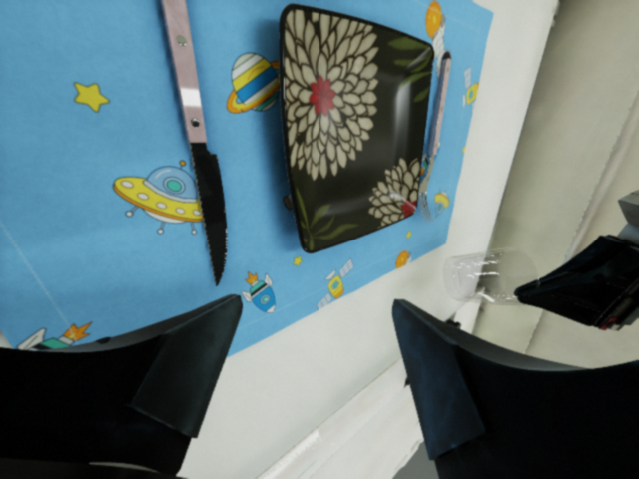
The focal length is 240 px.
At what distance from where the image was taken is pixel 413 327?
0.109 metres

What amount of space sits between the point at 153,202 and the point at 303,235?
118 millimetres

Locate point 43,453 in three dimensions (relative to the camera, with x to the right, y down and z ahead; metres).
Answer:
(-0.057, 0.044, 0.050)

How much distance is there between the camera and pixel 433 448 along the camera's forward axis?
93 mm

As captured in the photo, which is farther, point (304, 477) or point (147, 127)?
point (304, 477)

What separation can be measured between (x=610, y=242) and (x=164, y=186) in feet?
1.546

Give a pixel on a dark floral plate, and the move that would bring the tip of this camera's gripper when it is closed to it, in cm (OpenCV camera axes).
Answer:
[335, 124], offset (1.7, -14.3, 9.8)

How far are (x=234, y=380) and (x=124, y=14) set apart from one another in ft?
1.031

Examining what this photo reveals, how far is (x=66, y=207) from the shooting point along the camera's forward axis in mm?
147

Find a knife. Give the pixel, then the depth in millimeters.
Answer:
[211, 202], 192 millimeters

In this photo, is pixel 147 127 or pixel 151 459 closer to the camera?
pixel 151 459

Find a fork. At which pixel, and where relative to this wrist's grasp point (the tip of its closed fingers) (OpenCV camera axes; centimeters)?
(438, 120), offset (16.5, -19.4, 19.4)

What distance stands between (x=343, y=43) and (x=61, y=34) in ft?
0.605

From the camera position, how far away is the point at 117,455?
6.8cm

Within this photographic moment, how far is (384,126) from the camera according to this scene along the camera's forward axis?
10.91 inches

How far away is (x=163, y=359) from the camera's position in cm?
8.1

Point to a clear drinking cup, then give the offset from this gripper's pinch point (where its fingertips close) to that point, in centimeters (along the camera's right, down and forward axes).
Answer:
[474, 276], offset (21.1, 2.0, 19.0)

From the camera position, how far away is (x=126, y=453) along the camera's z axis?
0.233 feet

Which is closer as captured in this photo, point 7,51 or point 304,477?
point 7,51

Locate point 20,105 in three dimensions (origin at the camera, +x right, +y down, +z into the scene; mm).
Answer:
(-155, -69, 126)

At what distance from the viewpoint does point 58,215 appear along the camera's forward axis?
146 millimetres
